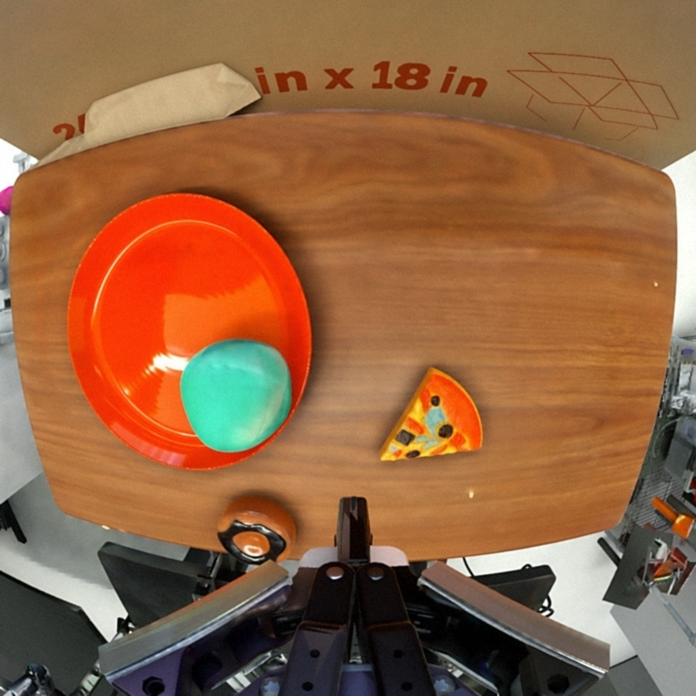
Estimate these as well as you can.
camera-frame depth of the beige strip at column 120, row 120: 18.4 centimetres.
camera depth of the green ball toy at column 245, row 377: 17.2 centimetres.
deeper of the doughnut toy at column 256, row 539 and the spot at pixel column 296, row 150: The doughnut toy at column 256, row 539.
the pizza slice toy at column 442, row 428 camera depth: 21.8 centimetres.
